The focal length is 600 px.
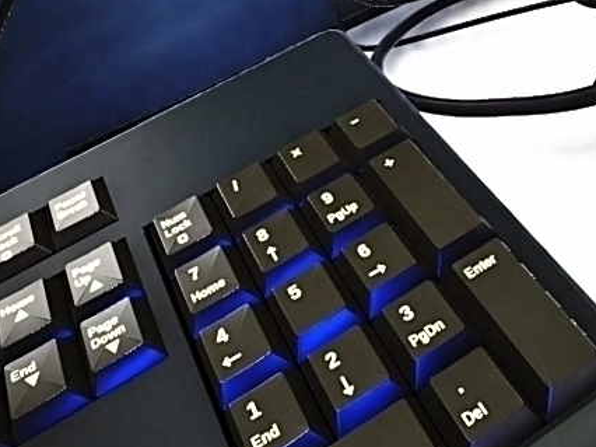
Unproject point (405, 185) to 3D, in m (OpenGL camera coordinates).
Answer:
(0.028, 0.010, -0.151)

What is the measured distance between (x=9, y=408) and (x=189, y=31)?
22.1cm

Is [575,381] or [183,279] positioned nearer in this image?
[575,381]

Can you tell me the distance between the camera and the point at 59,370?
0.148 metres

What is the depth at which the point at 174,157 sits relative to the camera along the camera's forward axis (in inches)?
7.14

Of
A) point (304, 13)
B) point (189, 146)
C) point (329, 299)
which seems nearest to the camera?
point (329, 299)

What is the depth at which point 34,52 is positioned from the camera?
0.296 meters

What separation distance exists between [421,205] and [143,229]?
7.7 centimetres

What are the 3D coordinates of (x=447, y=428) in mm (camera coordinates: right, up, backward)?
(30, -40, -122)

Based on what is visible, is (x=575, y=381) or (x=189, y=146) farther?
(x=189, y=146)

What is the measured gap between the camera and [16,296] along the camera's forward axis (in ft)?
0.536

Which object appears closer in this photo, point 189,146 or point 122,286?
point 122,286

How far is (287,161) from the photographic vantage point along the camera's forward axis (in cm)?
16.5

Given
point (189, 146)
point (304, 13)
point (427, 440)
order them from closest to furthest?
point (427, 440)
point (189, 146)
point (304, 13)

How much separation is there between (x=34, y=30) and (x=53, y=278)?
0.574 feet

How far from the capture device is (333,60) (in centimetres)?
18.7

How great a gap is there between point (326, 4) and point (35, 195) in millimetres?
219

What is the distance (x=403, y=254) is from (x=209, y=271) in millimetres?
48

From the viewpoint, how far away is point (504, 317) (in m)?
0.127

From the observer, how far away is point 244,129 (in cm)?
18.1

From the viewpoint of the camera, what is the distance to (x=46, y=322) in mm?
156

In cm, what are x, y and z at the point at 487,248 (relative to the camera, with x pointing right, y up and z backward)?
(4.4, -0.6, -13.6)

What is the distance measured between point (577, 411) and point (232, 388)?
7.2cm
